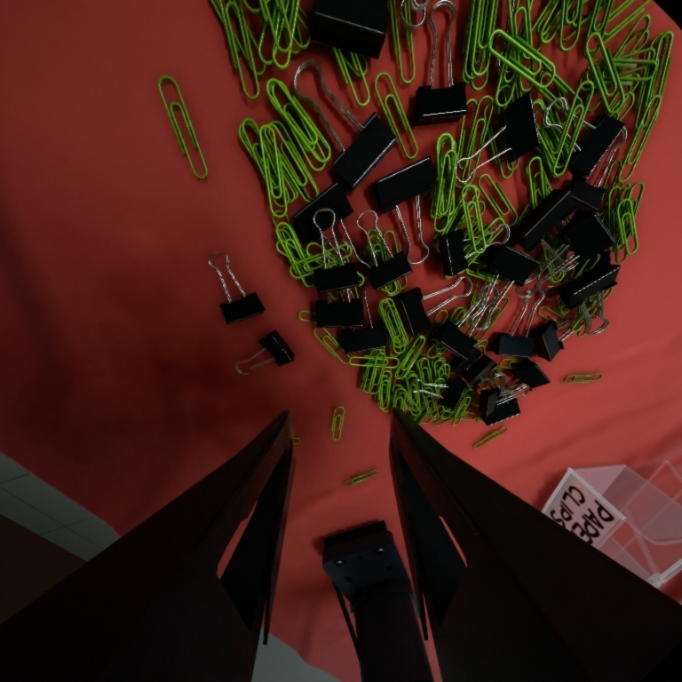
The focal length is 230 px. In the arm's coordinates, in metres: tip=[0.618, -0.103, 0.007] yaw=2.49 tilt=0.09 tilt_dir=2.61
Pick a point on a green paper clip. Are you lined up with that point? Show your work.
Green paper clip: pixel (269, 18)
Spot straight below the gripper: (332, 366)
Gap right in the image ≈ -0.015 m
Gap up in the image ≈ 0.140 m
Image right, in the arm's axes = (cos(yaw), sin(yaw)) = (cos(2.49), sin(2.49)) = (-0.795, 0.606)
Image up, in the arm's axes = (-sin(yaw), cos(yaw)) = (-0.606, -0.795)
Move = gap right * image right + gap up * image up = -0.015 * (-0.795, 0.606) + 0.140 * (-0.606, -0.795) = (-0.073, -0.120) m
Target = tip + move = (0.618, -0.103) + (-0.073, -0.120) = (0.545, -0.223) m
Length of the move = sqrt((-0.073)^2 + (-0.120)^2) = 0.140 m
Lined up (within 0.02 m)? 0.140 >= 0.02, so no
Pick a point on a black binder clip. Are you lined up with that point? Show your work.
Black binder clip: pixel (252, 306)
Spot straight below the gripper: (332, 366)
Gap right in the image ≈ -0.039 m
Gap up in the image ≈ 0.043 m
Image right, in the arm's axes = (cos(yaw), sin(yaw)) = (cos(2.49), sin(2.49)) = (-0.795, 0.606)
Image up, in the arm's axes = (-sin(yaw), cos(yaw)) = (-0.606, -0.795)
Move = gap right * image right + gap up * image up = -0.039 * (-0.795, 0.606) + 0.043 * (-0.606, -0.795) = (0.005, -0.058) m
Target = tip + move = (0.618, -0.103) + (0.005, -0.058) = (0.623, -0.161) m
Length of the move = sqrt(0.005^2 + (-0.058)^2) = 0.058 m
Lined up (within 0.02 m)? 0.058 >= 0.02, so no
